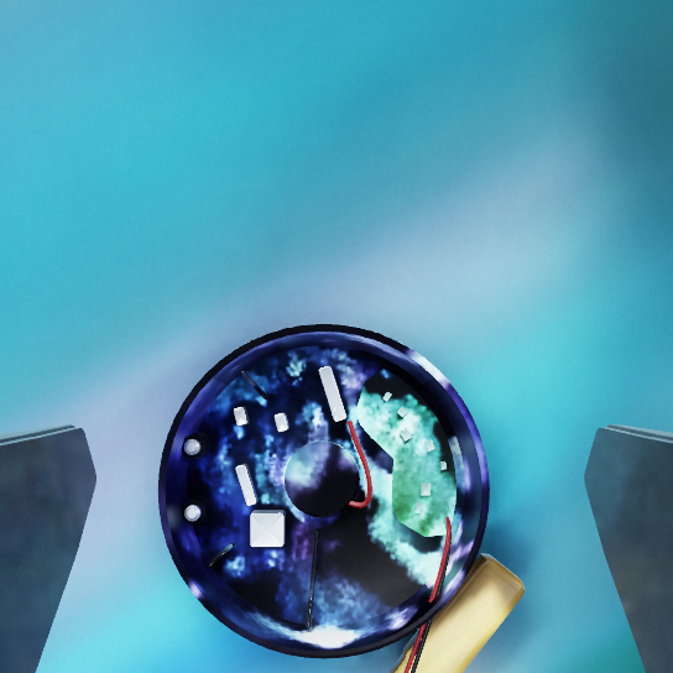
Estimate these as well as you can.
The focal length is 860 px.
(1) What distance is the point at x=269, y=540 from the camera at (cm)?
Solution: 15.2
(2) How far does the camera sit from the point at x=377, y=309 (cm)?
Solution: 16.6
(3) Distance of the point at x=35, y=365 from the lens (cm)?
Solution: 16.7
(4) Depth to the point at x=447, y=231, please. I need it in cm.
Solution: 16.7
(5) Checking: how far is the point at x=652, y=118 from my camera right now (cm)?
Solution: 16.8
